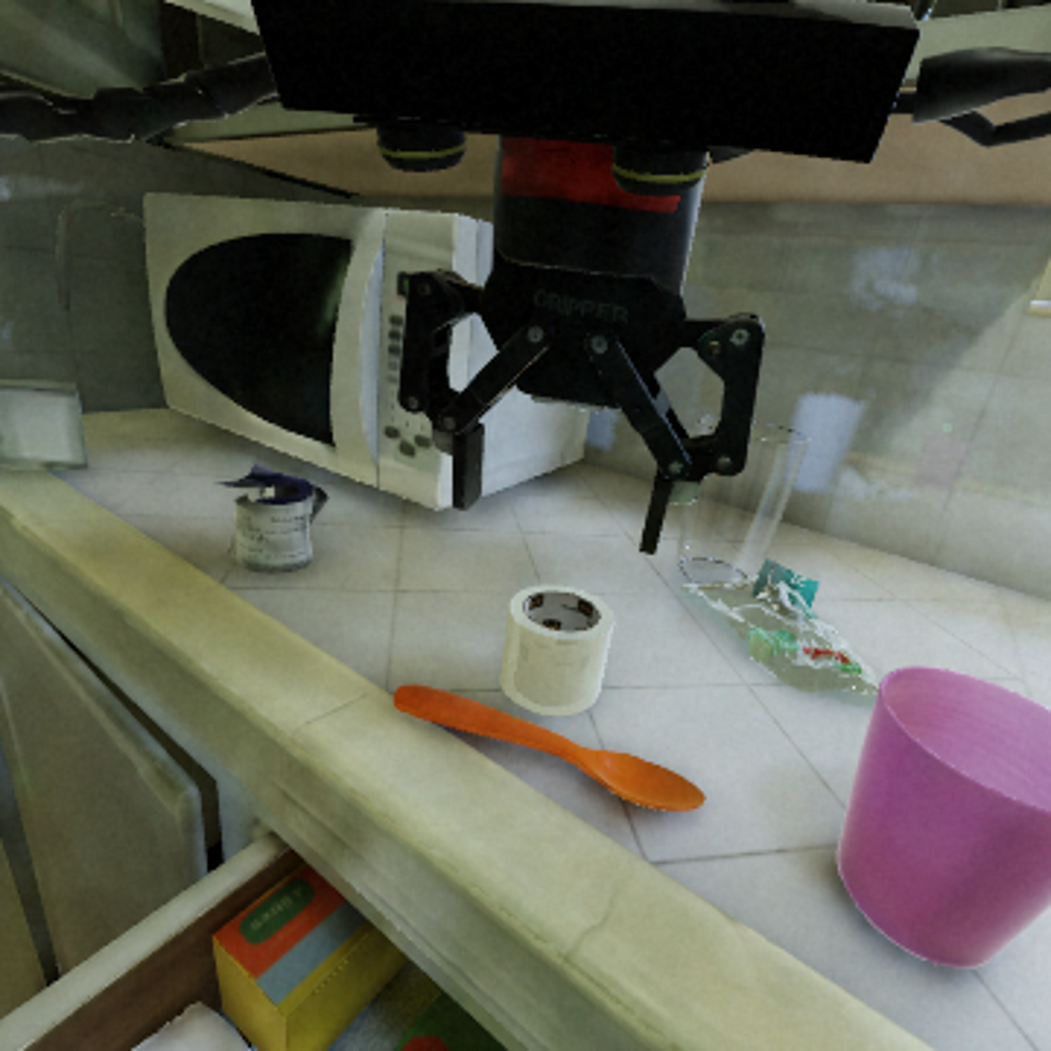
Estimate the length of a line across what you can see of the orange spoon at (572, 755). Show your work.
Actual span: about 15.6 cm
Edges: (397, 690), (703, 805)
Span in pixels = sqrt((703 - 397)^2 + (805 - 690)^2) = 327 px
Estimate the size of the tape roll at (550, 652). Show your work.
Actual span: about 7.1 cm
Edges: (548, 714), (564, 587)
Span in pixels = sqrt((564 - 548)^2 + (714 - 587)^2) = 128 px
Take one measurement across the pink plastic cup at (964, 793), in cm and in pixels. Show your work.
Actual span: about 10.4 cm
Edges: (855, 903), (1049, 709)
Span in pixels = sqrt((1049 - 855)^2 + (903 - 709)^2) = 274 px
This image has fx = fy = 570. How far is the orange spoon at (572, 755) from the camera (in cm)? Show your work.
Depth = focal length * actual span / span in pixels = 570 * 15.6 / 327 = 27.2 cm
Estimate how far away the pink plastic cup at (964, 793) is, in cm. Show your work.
Depth = focal length * actual span / span in pixels = 570 * 10.4 / 274 = 21.6 cm
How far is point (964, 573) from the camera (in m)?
0.57
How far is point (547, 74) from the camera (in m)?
0.11
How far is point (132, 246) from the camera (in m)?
0.69
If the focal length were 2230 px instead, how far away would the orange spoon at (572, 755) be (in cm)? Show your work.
Depth = focal length * actual span / span in pixels = 2230 * 15.6 / 327 = 106.4 cm
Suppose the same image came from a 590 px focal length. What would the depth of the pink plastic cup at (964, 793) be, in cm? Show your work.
Depth = focal length * actual span / span in pixels = 590 * 10.4 / 274 = 22.4 cm
